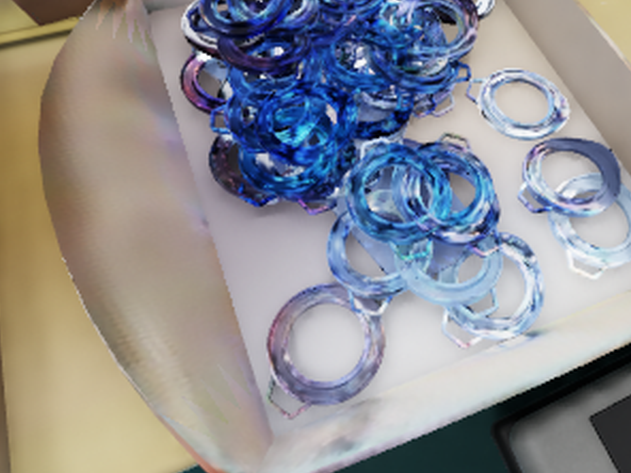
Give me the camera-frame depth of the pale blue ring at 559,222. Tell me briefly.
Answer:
26.9 centimetres, roughly.
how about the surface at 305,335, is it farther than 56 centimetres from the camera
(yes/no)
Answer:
No
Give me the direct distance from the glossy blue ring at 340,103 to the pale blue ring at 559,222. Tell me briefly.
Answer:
Close to 18.1 centimetres.
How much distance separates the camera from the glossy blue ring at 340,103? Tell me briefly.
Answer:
Around 30.4 centimetres.
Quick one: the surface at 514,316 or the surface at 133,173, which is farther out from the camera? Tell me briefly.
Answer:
The surface at 133,173.
